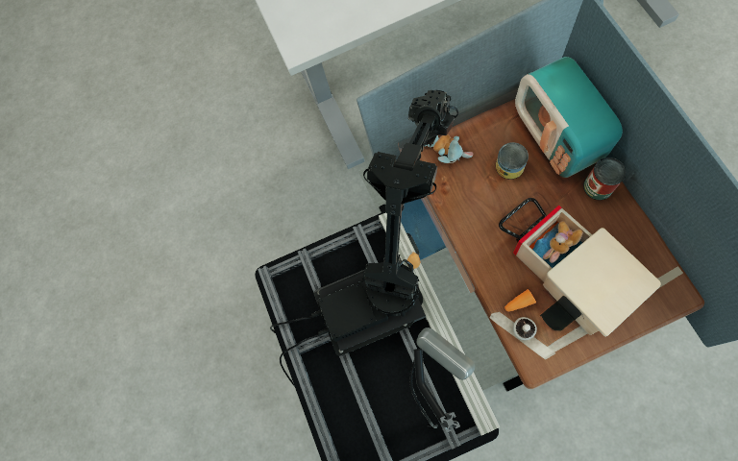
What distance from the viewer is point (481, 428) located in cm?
102.9

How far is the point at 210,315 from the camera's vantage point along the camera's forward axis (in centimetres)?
187.1

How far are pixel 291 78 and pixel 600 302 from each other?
1554mm

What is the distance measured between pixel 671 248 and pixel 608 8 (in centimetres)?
136.3

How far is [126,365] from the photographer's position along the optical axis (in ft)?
6.056

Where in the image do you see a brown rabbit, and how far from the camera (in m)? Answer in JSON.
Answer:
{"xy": [557, 245], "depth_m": 1.076}

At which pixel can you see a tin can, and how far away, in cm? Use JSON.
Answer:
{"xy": [516, 156], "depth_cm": 117.6}

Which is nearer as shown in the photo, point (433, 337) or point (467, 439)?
point (433, 337)

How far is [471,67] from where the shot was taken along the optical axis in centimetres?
121.1

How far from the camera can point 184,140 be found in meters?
2.113

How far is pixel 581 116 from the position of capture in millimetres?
1081

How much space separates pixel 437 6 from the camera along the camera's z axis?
1323 millimetres

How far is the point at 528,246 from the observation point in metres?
1.122

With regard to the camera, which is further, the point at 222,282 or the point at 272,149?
the point at 272,149

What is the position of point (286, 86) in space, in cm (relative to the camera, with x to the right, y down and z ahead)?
(-32.7, -57.1, 214.2)

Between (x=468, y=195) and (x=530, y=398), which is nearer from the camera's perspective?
(x=468, y=195)

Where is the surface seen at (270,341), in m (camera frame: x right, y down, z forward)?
(-0.333, 0.375, 1.818)

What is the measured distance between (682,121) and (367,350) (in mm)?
729

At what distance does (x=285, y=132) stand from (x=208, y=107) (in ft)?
1.151

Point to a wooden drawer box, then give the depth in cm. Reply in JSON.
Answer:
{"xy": [586, 283], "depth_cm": 102.2}
